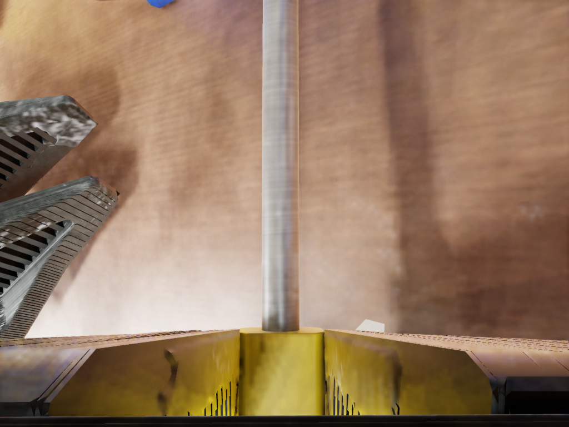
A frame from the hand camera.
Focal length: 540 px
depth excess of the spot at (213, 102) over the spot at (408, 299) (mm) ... 46
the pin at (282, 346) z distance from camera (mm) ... 96
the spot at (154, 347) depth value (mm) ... 41
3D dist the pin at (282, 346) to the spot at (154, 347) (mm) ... 57
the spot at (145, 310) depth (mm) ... 170
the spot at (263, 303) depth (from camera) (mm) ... 100
